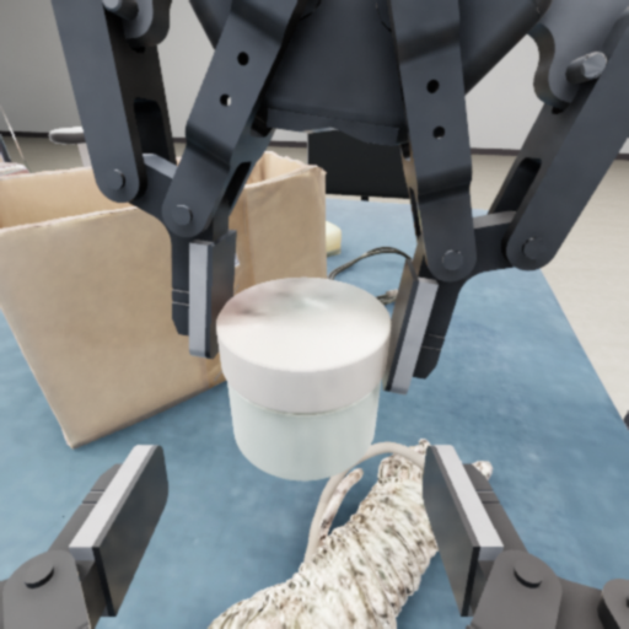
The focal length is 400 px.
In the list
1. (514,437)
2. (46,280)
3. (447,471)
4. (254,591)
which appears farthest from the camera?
(514,437)

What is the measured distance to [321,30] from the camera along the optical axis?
87mm

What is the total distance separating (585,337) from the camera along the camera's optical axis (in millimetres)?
1713

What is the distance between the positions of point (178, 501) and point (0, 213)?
251 millimetres

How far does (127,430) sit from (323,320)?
239 mm

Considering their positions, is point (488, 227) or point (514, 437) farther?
point (514, 437)

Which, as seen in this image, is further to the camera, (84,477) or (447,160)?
(84,477)

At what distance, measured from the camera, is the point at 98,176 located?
10.4cm

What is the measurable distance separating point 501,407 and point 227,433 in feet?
0.698

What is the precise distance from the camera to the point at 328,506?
21.8cm

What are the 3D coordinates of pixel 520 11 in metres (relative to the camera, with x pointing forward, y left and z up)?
(0.082, -0.042, 0.062)

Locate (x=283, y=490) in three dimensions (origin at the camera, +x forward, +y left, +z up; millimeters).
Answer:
(254, 20, -111)

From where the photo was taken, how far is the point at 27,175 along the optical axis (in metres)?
0.308

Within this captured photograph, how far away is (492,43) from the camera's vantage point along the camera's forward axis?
3.32 inches

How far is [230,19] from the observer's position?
0.083m

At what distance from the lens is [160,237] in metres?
0.253

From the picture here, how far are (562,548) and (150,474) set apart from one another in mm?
231
